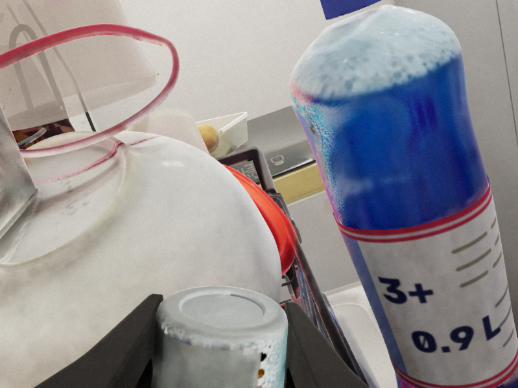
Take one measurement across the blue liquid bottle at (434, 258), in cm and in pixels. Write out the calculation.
Real size: about 6.4 cm
Edge pixels: (358, 276), (501, 244)
Apparent size = sqrt((501 - 358)^2 + (276 - 244)^2) = 147 px
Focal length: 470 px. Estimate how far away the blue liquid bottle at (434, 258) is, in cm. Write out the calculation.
Distance = focal length * real size / apparent size = 470 * 6.4 / 147 = 20.5 cm
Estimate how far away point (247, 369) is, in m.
0.092
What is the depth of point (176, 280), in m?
0.176
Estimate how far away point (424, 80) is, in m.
0.176
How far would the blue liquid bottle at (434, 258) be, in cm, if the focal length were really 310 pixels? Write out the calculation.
Distance = focal length * real size / apparent size = 310 * 6.4 / 147 = 13.5 cm
